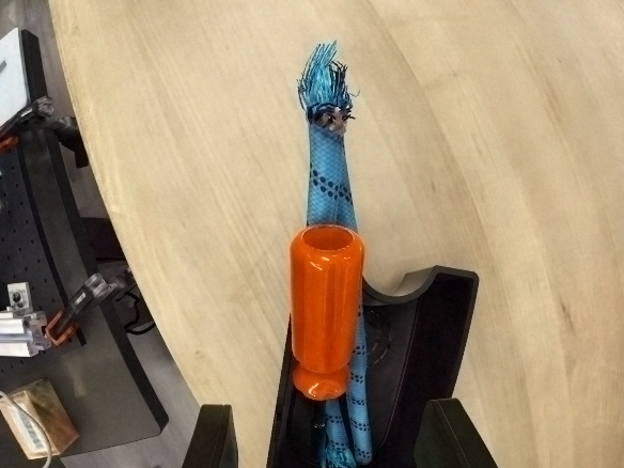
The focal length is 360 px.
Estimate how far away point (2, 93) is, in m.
0.336
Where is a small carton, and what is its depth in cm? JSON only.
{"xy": [40, 395], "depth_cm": 35.8}
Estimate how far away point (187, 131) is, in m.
0.225
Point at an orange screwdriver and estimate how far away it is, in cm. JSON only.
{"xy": [320, 269], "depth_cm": 12.9}
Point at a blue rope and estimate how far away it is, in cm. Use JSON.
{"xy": [323, 193], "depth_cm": 14.3}
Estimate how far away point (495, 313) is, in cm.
23.7
